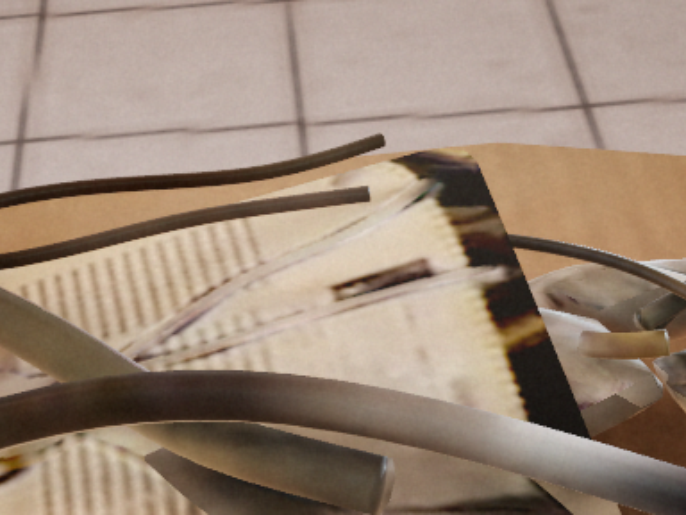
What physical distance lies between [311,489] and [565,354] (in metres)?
0.14

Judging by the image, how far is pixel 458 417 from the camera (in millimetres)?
266

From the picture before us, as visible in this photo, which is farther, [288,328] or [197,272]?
[197,272]

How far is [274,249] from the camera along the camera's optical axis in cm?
35.8

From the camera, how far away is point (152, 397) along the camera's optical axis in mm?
276

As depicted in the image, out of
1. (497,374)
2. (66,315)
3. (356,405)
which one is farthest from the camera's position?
(66,315)

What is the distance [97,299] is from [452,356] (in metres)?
0.07

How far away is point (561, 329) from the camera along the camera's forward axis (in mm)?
421

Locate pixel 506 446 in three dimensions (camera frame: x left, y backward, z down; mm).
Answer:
(-20, -264, 23)

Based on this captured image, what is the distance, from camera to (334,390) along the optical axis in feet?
0.89

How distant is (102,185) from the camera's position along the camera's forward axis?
1.145ft

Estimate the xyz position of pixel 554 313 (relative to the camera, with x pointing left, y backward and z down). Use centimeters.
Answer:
(-4.2, -42.8, 1.1)

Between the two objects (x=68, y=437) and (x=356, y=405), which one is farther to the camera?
(x=68, y=437)

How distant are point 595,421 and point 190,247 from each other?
0.09 meters

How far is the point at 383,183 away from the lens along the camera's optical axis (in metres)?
0.37

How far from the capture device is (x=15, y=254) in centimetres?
33.5

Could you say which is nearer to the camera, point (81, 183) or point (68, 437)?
point (68, 437)

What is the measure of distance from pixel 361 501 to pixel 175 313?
8.5 centimetres

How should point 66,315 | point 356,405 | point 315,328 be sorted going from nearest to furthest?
point 356,405, point 315,328, point 66,315

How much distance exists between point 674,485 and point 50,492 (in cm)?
9.9

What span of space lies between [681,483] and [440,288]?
0.272ft

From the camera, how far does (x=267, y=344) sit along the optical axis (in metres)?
0.33

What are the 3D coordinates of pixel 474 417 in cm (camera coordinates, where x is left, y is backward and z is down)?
(-1.6, -26.7, 2.0)
